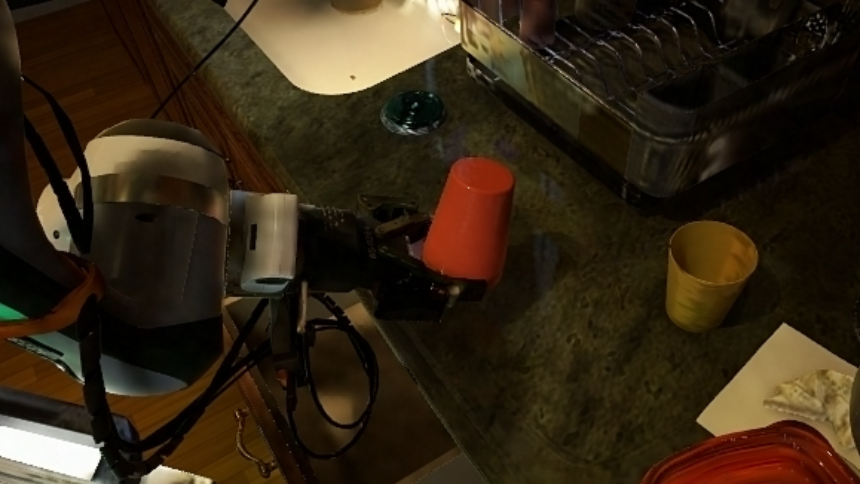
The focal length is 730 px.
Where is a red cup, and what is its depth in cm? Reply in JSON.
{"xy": [465, 235], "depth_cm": 61.5}
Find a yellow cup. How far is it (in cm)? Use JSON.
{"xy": [698, 282], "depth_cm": 63.0}
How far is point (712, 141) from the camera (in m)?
0.710
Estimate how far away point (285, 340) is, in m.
0.611
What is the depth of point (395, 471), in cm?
80.8
